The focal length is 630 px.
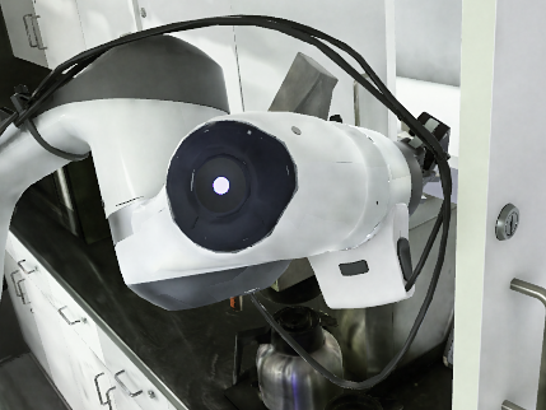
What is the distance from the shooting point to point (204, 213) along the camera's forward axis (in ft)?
1.06

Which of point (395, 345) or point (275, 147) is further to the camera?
point (395, 345)

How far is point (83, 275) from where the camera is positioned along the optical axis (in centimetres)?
175.7

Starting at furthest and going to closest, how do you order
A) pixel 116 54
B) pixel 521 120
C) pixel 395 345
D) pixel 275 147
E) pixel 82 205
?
pixel 82 205 > pixel 395 345 > pixel 116 54 > pixel 521 120 > pixel 275 147

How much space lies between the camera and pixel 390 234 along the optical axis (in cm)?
42.2

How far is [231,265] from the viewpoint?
369mm

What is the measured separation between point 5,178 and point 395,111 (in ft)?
0.91

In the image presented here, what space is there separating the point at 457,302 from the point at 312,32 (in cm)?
19.6

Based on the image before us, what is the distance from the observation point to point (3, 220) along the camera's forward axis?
486 millimetres

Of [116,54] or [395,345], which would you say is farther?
[395,345]

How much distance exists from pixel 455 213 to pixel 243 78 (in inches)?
18.69

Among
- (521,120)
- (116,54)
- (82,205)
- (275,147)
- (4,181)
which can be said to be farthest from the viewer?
(82,205)

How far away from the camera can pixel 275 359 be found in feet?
3.76

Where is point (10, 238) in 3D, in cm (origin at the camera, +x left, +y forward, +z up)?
(93.8, 225.7, -12.1)

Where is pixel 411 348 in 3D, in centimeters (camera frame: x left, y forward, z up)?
(-26.9, 122.2, -27.8)

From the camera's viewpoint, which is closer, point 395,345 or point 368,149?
point 368,149

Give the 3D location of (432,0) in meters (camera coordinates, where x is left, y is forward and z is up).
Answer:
(-0.301, 1.201, 0.387)

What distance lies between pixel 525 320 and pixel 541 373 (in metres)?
0.04

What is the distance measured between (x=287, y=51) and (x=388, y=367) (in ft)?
2.51

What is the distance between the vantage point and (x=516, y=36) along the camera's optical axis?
1.090 feet

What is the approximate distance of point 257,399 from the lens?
1224mm

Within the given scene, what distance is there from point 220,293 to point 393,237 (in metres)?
0.12

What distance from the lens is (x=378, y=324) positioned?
3.832 ft
